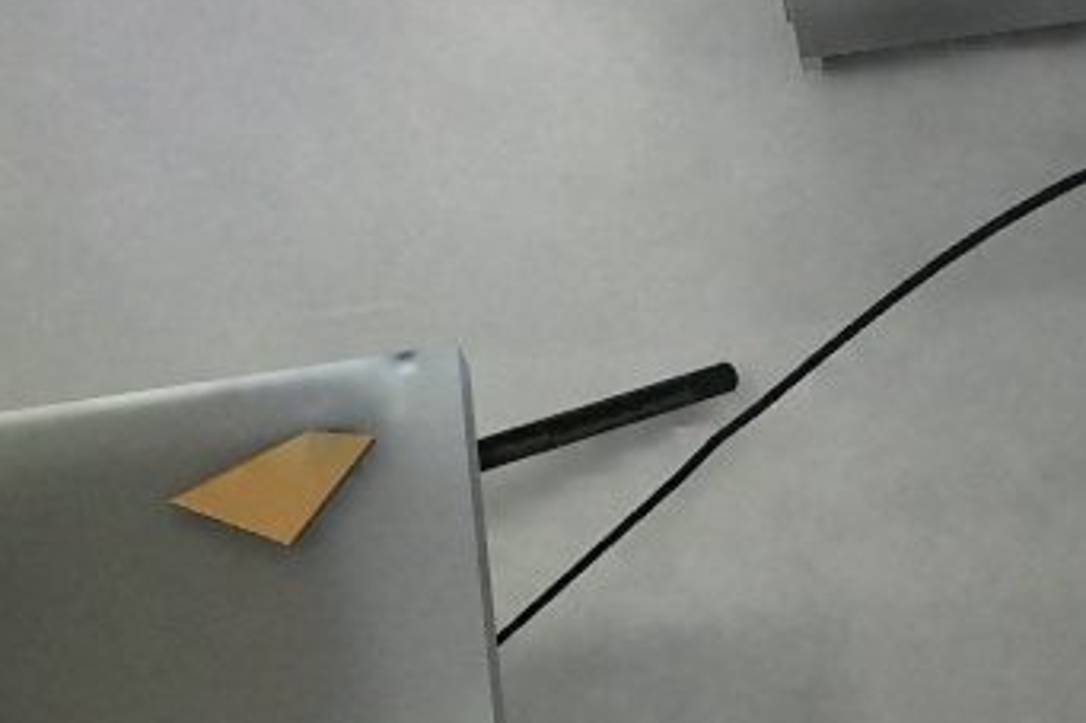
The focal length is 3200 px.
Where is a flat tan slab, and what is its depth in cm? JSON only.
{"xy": [256, 488], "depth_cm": 109.1}
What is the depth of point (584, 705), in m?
1.782
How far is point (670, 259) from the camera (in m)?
1.864
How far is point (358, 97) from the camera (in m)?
1.913
